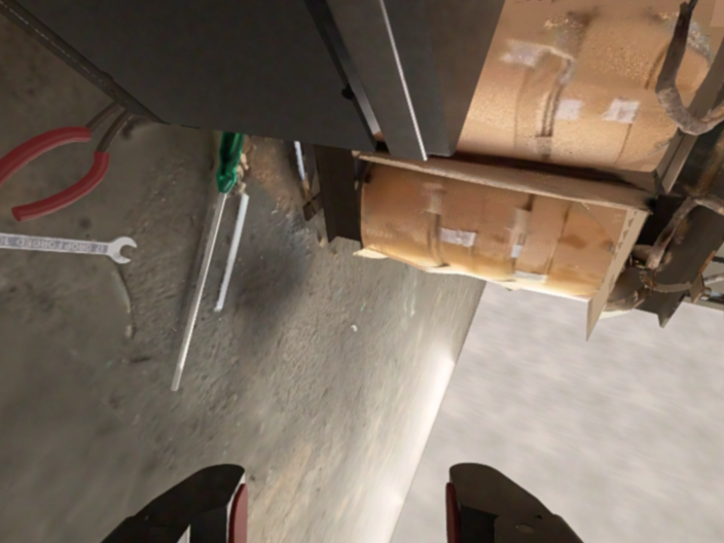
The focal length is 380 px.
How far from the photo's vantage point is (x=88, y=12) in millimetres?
131

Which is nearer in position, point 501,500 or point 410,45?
point 410,45

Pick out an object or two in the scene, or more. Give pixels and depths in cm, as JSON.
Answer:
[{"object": "white strip", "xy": [242, 208], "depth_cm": 64.2}, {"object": "green handled screwdriver", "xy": [225, 168], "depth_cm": 56.1}]

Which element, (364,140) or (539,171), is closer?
(364,140)

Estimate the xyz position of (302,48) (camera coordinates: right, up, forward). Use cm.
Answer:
(-1.7, 6.6, 11.2)

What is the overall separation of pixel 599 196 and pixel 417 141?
0.532 metres

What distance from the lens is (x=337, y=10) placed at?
0.322ft

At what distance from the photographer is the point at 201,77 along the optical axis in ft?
0.481

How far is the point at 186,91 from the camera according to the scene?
16.1 cm

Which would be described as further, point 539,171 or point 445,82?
point 539,171

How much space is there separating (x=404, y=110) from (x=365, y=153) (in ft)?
1.917

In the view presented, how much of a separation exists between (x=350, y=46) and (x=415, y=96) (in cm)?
2.5

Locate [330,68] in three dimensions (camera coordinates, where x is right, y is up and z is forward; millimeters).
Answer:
(-10, 62, 116)

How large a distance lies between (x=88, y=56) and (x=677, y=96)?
49.8cm

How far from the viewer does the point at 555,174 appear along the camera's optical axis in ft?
1.954

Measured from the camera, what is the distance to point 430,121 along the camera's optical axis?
0.424ft

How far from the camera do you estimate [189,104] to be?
17.2 cm

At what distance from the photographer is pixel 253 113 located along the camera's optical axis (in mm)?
160
